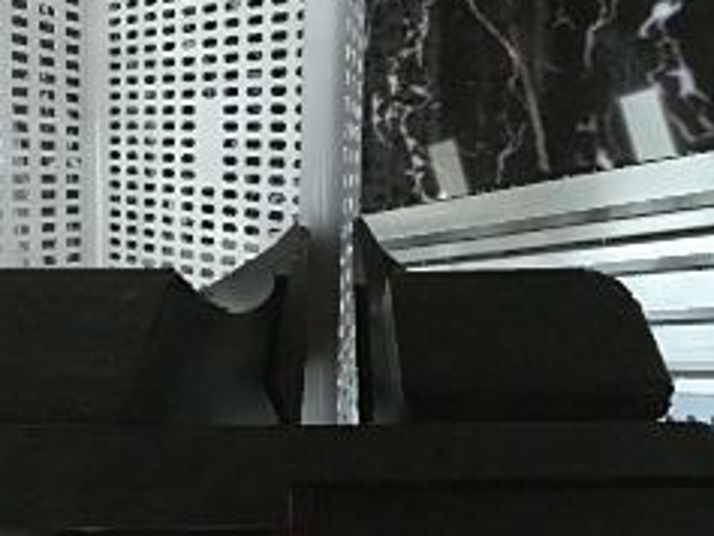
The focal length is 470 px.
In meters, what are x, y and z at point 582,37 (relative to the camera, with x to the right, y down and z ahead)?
(0.132, -0.139, 0.248)

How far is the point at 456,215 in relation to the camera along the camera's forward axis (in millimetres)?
318

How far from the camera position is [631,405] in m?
0.04

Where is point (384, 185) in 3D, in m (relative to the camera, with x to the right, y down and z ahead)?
(0.021, -0.070, 0.336)

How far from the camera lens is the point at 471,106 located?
289 mm

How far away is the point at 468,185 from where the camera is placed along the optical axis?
0.31m

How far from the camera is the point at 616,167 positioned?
262mm

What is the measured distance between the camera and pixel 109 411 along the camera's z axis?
33 mm

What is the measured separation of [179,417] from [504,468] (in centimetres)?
2.7

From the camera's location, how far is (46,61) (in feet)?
1.62

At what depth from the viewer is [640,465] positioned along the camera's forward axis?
0.03 m

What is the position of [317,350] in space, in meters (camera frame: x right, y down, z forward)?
(-0.010, 0.018, 0.137)

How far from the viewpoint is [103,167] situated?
300mm
